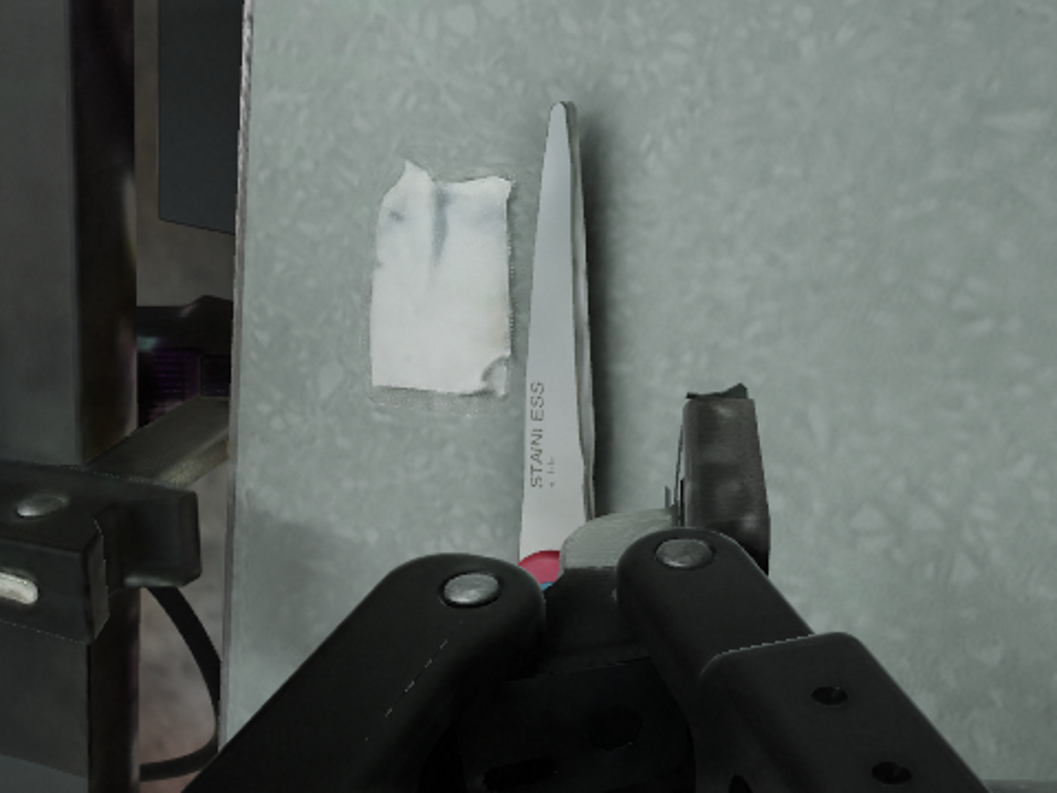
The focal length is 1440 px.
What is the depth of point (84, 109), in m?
0.247
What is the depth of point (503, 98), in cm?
23.6
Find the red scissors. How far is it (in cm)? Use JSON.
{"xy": [551, 335], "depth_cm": 24.1}
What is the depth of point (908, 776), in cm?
8.9
